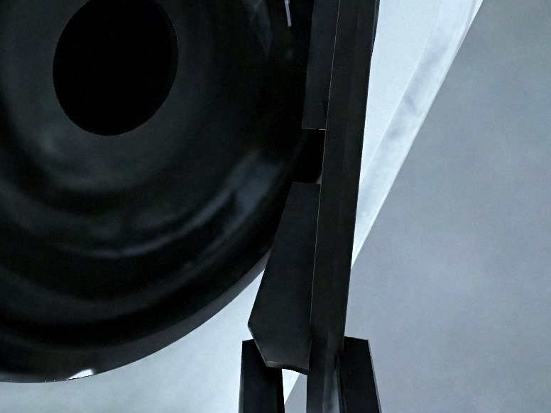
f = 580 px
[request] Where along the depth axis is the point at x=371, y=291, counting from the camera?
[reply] 53.1cm from the camera.
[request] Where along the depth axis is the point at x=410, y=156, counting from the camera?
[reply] 52.3cm from the camera.
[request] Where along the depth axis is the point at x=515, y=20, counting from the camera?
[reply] 48.4cm from the camera.
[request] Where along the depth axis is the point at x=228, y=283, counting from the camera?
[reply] 22.2cm from the camera.
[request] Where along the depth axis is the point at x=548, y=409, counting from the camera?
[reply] 44.3cm from the camera.
